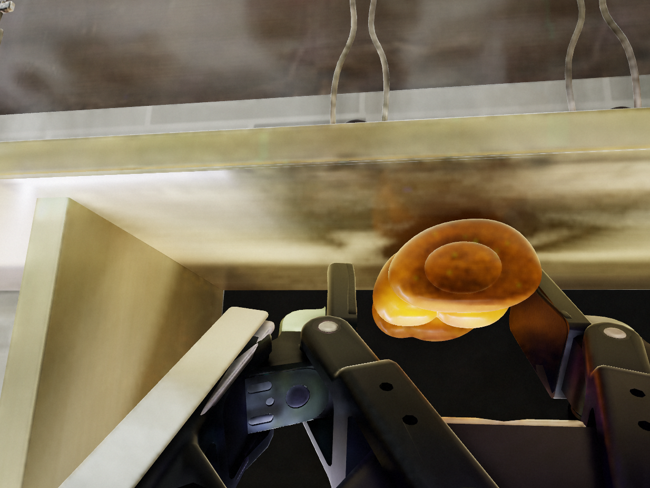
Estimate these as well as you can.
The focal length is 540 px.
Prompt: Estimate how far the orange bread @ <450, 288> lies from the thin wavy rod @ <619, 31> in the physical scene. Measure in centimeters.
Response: 15.6

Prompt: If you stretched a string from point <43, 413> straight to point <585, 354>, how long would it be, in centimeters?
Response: 12.2

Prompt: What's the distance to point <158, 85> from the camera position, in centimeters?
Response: 31.5

